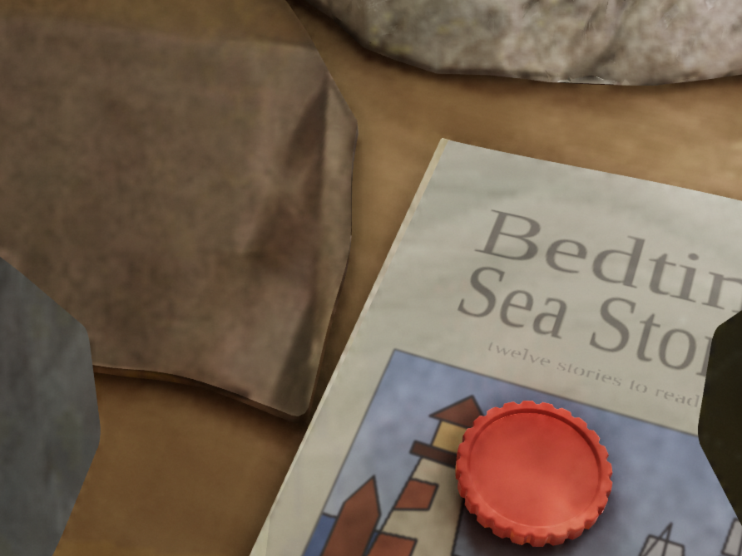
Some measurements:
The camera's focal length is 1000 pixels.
Along the gripper's own axes, the red disc located at (535, 478) is offset from the fingertips by 34 mm to the right, 88 mm down and 101 mm forward.
The lateral shift required before the jaws line up with the spot at pixel (283, 386) is 24 mm to the left.
The vertical component of the spot at pixel (283, 386)'s offset from the gripper axis, in the wrist image, is 93 mm down.
Moving straight along its axis, the tool tip reaches the level of the spot at pixel (283, 386) after 145 mm.
Right now, the spot at pixel (61, 173) is 235 mm from the gripper tips.
